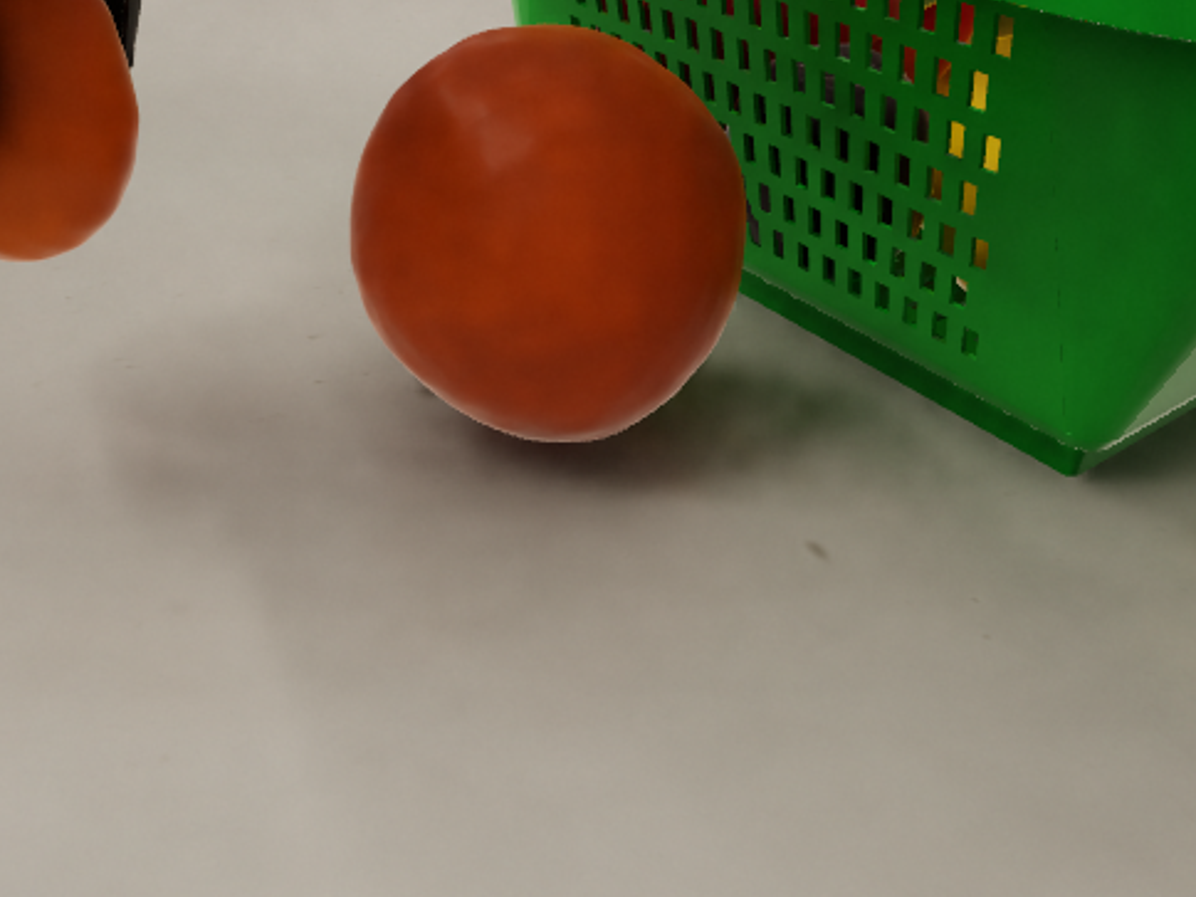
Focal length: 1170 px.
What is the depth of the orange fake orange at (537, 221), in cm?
20.1
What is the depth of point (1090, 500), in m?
0.233
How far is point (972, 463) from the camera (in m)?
0.240
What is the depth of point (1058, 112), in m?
0.188
